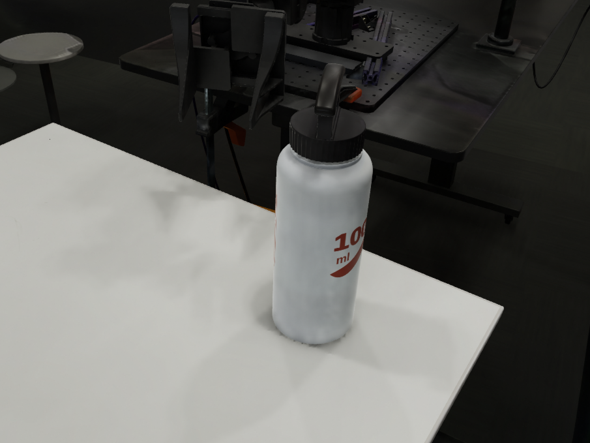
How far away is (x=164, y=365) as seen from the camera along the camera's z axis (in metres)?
0.643

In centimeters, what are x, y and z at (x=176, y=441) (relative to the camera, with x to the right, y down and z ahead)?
(-10.6, 19.7, 57.2)

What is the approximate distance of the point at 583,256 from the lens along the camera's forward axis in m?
1.998

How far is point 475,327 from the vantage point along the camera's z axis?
70.3 cm

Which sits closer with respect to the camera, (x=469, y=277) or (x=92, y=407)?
(x=92, y=407)

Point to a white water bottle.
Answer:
(334, 205)

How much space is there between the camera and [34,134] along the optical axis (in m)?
1.021

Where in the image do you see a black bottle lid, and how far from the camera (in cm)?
[337,137], 54.9 cm

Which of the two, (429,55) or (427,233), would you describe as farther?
(427,233)

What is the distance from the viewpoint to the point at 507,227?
2.119 m

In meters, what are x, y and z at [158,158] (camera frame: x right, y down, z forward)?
(-0.511, -0.234, 2.414)

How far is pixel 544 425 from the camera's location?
4.794 ft

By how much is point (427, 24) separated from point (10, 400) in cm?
99.3

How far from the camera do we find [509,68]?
110.4 centimetres

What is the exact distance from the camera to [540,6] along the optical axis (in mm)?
1416

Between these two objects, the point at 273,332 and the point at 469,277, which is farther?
the point at 469,277

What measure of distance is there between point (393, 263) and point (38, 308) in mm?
413

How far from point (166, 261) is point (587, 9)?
3.330 feet

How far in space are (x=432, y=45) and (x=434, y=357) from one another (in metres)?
0.675
